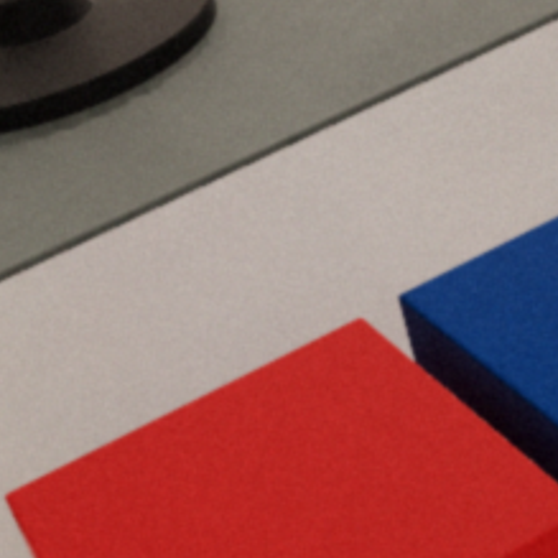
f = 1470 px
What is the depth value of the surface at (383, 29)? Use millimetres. Somewhere near 412 mm.
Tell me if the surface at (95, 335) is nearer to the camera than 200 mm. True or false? false
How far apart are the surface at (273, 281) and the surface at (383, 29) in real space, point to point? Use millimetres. About 141 mm apart.
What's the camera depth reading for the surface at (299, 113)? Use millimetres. That's 380 mm.
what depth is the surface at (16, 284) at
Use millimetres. The depth is 322 mm.
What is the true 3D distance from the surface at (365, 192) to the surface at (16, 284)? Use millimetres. roughly 79 mm
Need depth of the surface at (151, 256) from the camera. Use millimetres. The surface at (151, 256) sits about 317 mm away.
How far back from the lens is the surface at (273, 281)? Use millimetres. Maybe 294 mm.
